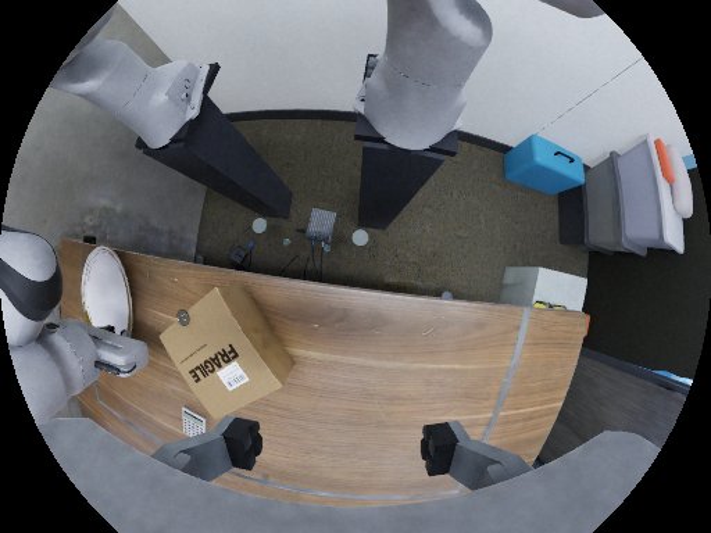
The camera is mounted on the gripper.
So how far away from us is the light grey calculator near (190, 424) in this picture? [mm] ~358mm
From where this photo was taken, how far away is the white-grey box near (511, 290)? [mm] ~1125mm
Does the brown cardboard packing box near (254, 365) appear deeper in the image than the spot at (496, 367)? No
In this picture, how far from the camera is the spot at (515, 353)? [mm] ~368mm
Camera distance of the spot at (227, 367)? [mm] ~283mm
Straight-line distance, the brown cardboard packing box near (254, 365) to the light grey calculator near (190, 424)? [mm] ~304mm
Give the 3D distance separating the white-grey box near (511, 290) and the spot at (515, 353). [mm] ~928mm
